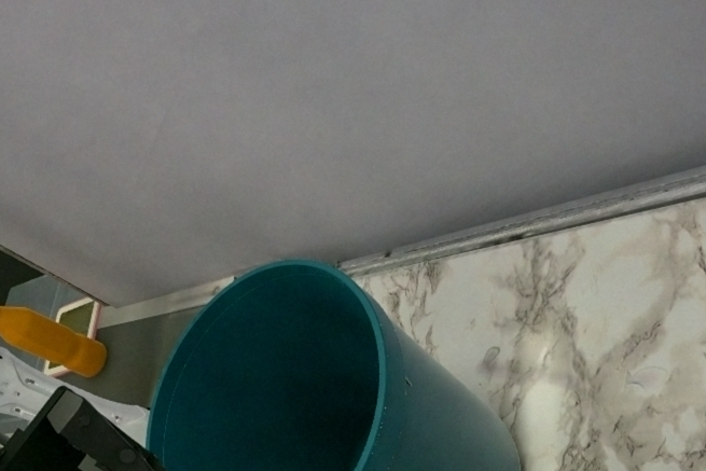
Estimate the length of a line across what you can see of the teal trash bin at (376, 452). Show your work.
Actual size ~ 31.9 cm
Edges: (151, 406), (508, 431)
Size in the image = sqrt((508 - 151)**2 + (431 - 406)**2) = 358 px
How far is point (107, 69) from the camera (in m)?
0.72
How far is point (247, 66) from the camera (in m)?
0.68
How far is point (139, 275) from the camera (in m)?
1.13
